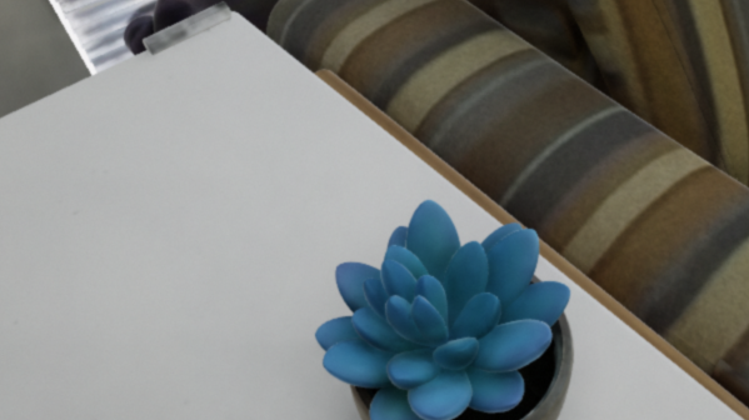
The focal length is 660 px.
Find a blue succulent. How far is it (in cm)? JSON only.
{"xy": [490, 396], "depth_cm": 14.6}
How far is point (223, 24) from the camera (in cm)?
34.4
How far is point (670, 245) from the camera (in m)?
0.319
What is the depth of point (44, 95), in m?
0.691
